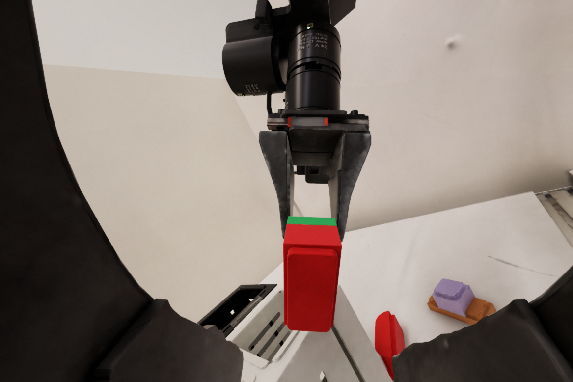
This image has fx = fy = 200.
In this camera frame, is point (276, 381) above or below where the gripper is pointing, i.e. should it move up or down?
Move down in the image.

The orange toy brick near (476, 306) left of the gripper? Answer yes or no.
no

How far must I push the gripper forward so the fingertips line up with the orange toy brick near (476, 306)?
Roughly 6.5 inches.

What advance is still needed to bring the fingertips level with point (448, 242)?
Roughly 12.6 inches ahead of the tips.

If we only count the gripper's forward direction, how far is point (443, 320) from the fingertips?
I'd say 7.3 inches.

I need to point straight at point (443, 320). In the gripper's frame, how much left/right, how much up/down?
The alignment correction needed for point (443, 320) in the end effector's frame is 7.0 inches right and 3.7 inches down.

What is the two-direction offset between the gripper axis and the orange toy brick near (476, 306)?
Move the gripper 8.0 inches right and 2.6 inches down.

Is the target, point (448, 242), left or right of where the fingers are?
Right!

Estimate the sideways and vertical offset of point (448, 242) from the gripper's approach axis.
In the end effector's frame, pointing the fingers straight at point (448, 242) calls for a shift of 11.4 inches right and 1.0 inches down.

